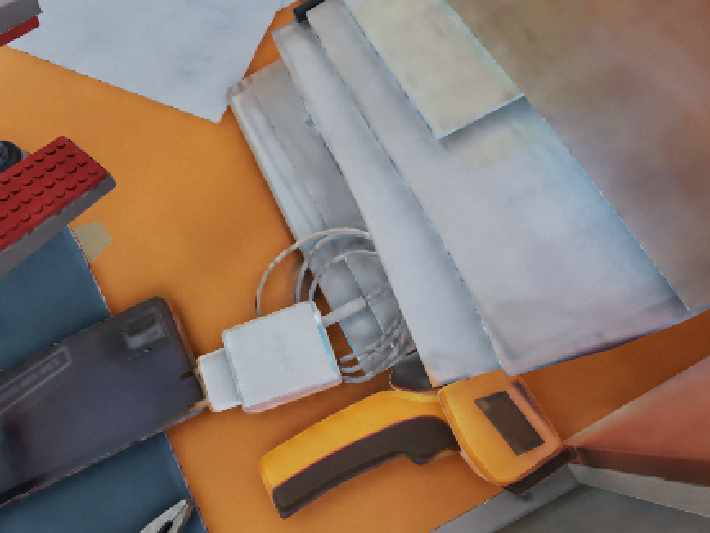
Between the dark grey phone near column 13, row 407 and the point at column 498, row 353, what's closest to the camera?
point at column 498, row 353
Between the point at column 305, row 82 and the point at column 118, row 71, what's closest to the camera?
point at column 305, row 82
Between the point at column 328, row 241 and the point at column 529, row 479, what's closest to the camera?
point at column 529, row 479
